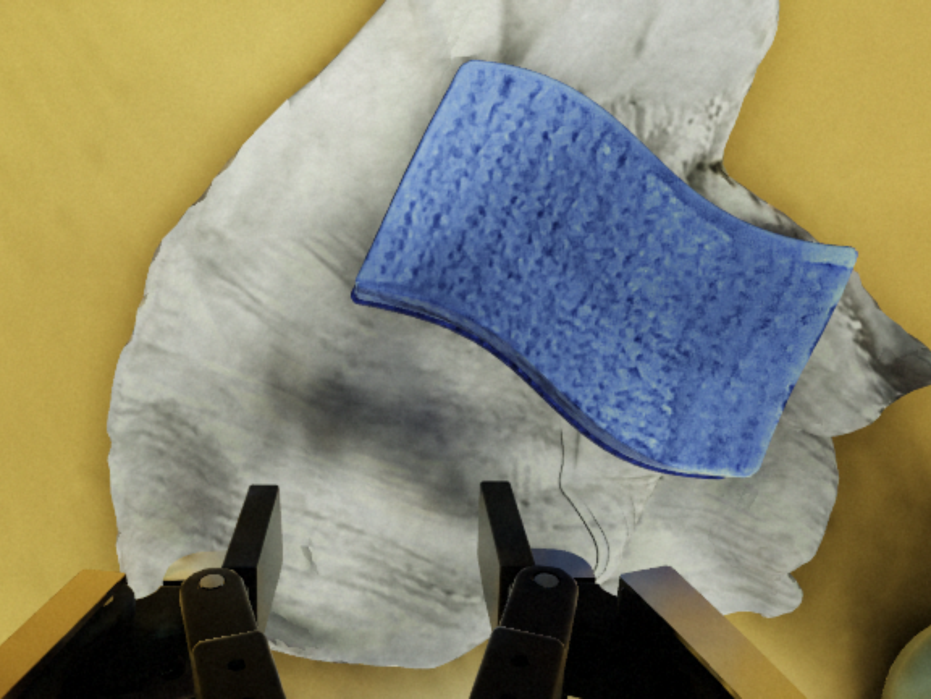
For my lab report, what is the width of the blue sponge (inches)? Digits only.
2.5
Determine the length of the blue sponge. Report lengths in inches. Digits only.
4.3
